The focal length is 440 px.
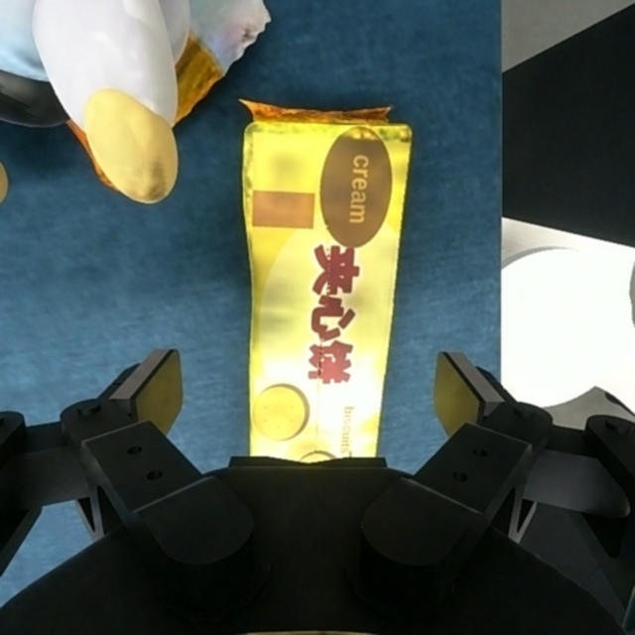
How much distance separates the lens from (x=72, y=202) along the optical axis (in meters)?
0.193

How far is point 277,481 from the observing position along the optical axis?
8.0 centimetres

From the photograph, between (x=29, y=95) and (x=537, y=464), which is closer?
(x=537, y=464)

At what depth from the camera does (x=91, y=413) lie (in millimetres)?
99

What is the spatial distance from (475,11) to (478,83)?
0.026m

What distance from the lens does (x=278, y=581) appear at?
2.37 inches

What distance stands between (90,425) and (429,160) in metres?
0.162

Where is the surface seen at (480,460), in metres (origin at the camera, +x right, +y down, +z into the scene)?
(0.028, 0.025, 0.077)

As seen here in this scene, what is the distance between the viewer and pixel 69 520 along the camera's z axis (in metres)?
0.246

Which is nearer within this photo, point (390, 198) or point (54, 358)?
point (390, 198)

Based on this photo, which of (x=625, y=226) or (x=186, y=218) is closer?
(x=186, y=218)

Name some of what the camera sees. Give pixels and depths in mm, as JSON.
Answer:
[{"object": "yellow snack package", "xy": [312, 333], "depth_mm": 164}]

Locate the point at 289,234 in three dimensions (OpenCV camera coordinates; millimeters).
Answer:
(-10, -29, 153)

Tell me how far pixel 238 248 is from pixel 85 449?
0.431ft

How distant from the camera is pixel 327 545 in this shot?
66mm

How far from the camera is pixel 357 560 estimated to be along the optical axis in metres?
0.063

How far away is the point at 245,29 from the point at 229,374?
149mm

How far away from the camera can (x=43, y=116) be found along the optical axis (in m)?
0.129
